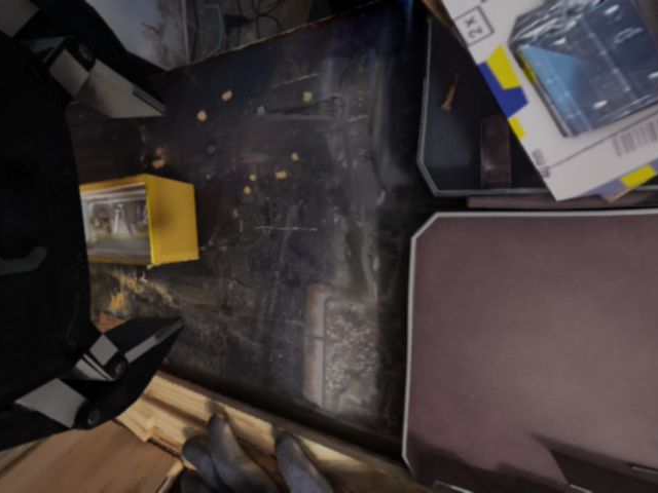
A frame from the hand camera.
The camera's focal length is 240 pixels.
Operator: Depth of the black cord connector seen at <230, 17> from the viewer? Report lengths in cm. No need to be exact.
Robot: 106 cm
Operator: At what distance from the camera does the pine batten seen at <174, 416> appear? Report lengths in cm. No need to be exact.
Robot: 25 cm
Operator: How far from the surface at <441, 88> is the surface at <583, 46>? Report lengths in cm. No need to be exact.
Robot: 7 cm
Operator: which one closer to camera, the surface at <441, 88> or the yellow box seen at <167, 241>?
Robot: The surface at <441, 88>
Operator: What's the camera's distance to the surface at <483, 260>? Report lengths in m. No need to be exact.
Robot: 0.17 m
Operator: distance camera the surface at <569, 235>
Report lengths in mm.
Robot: 159 mm
